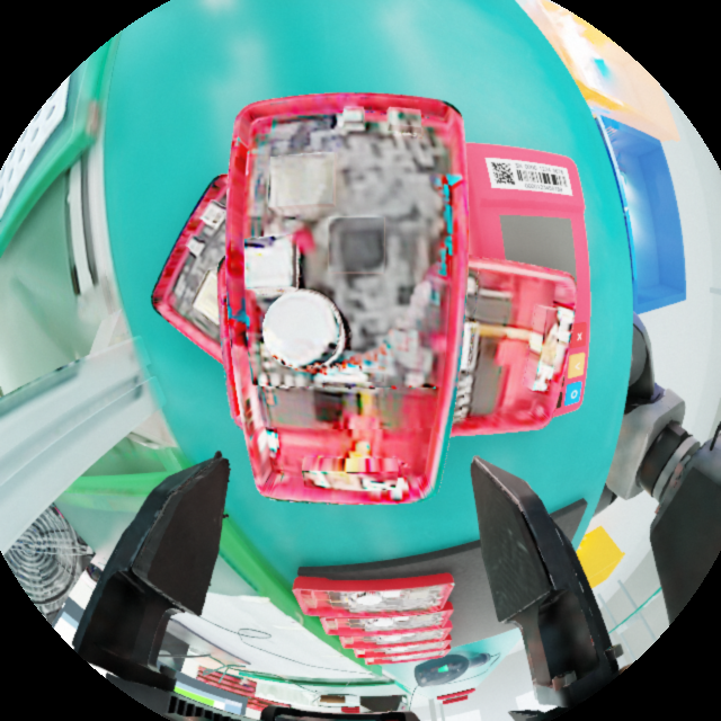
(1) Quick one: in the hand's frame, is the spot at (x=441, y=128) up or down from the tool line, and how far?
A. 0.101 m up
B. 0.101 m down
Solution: A
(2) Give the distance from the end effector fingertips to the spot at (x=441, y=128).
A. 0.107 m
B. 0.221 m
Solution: A
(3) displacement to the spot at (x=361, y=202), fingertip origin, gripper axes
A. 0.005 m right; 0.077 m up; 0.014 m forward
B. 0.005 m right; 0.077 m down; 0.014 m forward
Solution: A
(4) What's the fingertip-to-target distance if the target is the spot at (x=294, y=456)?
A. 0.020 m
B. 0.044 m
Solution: A
